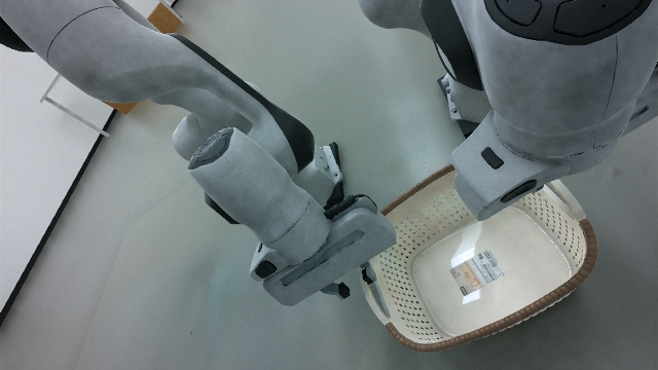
- depth from camera for point x=476, y=260
(Unit: cm) Tell me briefly.
- It's 53.7 cm away.
- Give me the range from the camera to point x=553, y=237. (Unit: cm) Tell me briefly.
- Somewhere near 48.4 cm.
- In this picture, how far from the camera is point x=83, y=64 in cm? Tell me briefly.
- Maybe 34.1 cm.
- Depth-wise, which is further back, point x=648, y=47 or point x=651, y=288? Tell me briefly.
- That would be point x=651, y=288.
- depth from camera for point x=181, y=50
(Unit: cm) Tell me briefly.
- It's 38.6 cm away.
- need distance point x=205, y=131 to point x=553, y=237
(Unit: cm) Tell me briefly.
- Best guess: 65.2 cm.
- Need depth of point x=205, y=131 from the camera. (Unit: cm) Tell me briefly.
- Somewhere near 60.9 cm.
